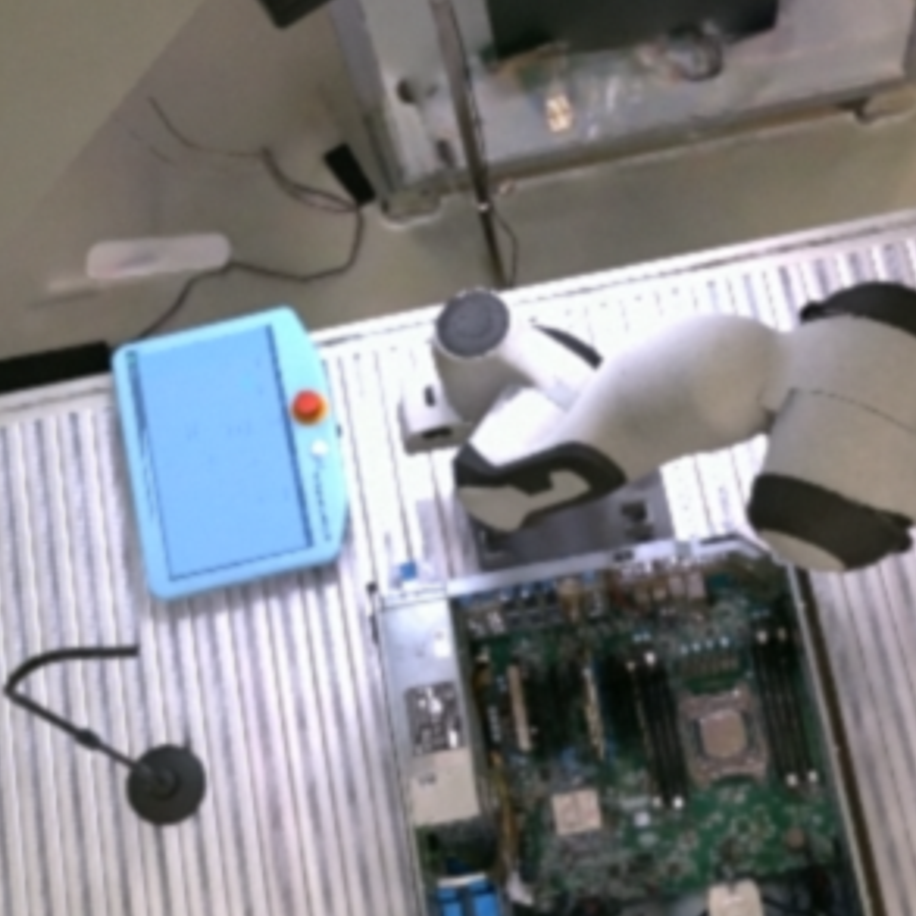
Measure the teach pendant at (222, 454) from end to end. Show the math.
Real size ≈ 23.0 cm
Edges: (131, 476), (340, 427)
Size in pixels = sqrt((340 - 131)^2 + (476 - 427)^2) = 215 px
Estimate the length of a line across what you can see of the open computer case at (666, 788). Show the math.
Real size ≈ 41.4 cm
Edges: (407, 829), (852, 760)
Size in pixels = sqrt((852 - 407)^2 + (829 - 760)^2) = 450 px
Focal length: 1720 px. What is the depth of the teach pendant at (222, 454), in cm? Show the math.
Distance from the camera = focal length * real size / size in pixels = 1720 * 23.0 / 215 = 184.0 cm
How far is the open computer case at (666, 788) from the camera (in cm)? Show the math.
Distance from the camera = focal length * real size / size in pixels = 1720 * 41.4 / 450 = 158.2 cm
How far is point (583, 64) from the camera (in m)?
2.672
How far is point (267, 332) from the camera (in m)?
1.886
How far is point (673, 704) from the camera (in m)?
1.739
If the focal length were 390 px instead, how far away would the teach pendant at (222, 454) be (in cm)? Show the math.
Distance from the camera = focal length * real size / size in pixels = 390 * 23.0 / 215 = 41.7 cm
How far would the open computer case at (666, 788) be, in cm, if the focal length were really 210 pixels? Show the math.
Distance from the camera = focal length * real size / size in pixels = 210 * 41.4 / 450 = 19.3 cm
